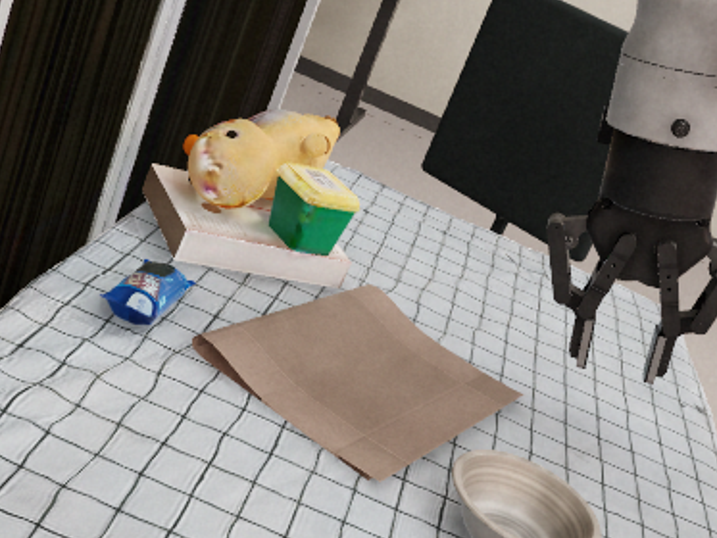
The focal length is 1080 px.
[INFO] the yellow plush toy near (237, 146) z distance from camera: 1165 mm
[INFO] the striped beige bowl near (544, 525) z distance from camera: 932 mm
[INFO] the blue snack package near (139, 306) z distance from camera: 976 mm
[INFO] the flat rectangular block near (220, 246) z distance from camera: 1152 mm
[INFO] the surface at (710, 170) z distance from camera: 678 mm
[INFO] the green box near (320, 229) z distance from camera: 1178 mm
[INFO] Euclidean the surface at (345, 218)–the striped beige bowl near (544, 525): 414 mm
